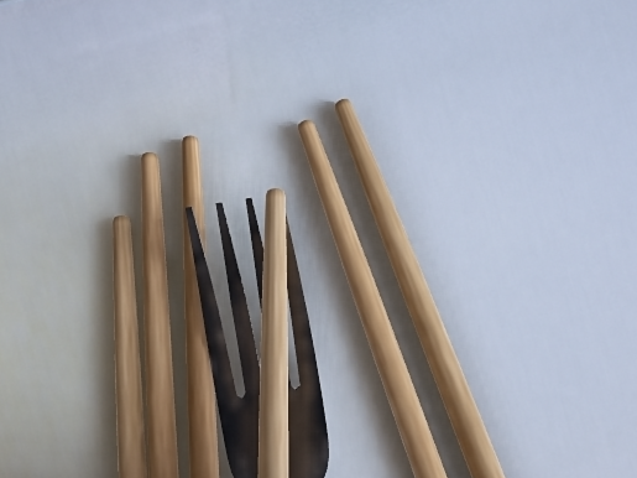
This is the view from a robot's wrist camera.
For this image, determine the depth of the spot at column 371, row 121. About 5.2 in
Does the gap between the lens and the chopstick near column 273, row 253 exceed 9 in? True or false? False
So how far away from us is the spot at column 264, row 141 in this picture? About 5.1 in
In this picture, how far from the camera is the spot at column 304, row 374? About 4.9 in
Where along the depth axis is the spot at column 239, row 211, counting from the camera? About 5.1 in
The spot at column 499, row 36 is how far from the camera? About 5.3 in
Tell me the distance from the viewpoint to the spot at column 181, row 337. About 5.0 in
